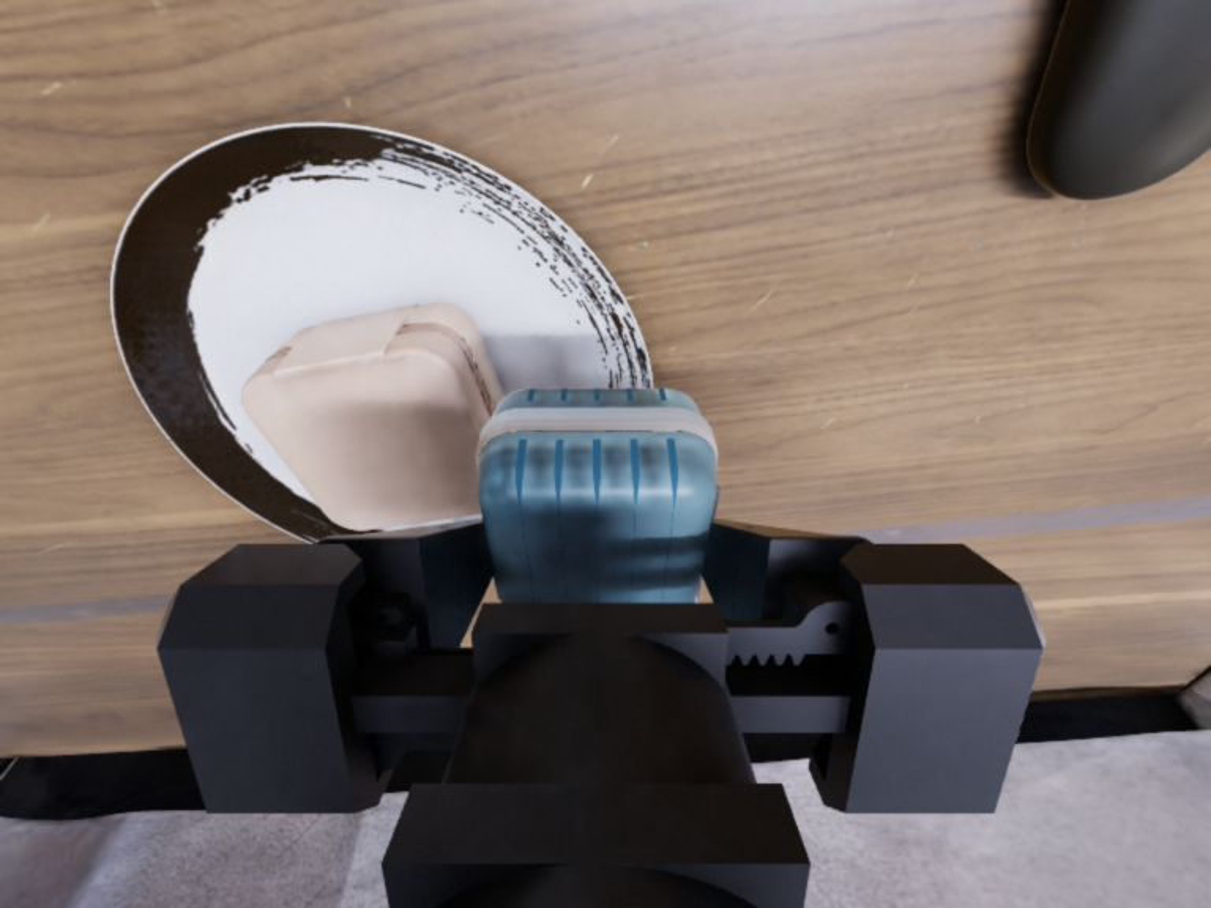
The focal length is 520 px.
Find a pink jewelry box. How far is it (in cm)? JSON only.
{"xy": [421, 401], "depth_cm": 22.3}
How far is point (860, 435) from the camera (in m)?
0.302
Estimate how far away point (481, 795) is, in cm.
6.6
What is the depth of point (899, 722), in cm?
10.9
